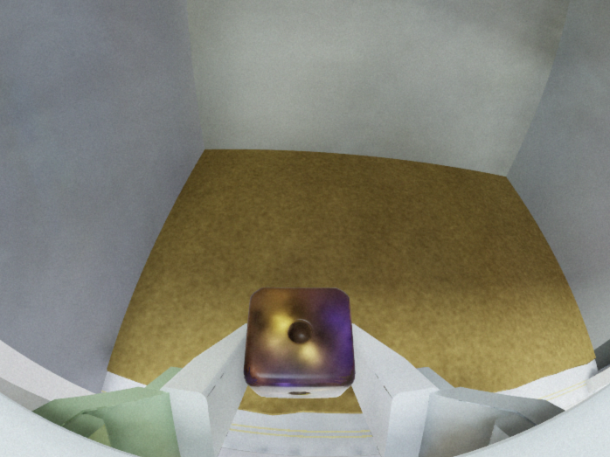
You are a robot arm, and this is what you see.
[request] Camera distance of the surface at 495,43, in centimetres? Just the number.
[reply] 23.9
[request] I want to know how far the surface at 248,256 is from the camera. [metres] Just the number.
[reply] 0.250
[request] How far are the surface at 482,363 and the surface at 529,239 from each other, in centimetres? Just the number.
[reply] 19.6
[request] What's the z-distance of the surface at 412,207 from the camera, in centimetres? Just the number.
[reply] 30.7
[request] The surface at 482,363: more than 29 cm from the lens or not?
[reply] No
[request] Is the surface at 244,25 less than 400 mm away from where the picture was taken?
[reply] Yes
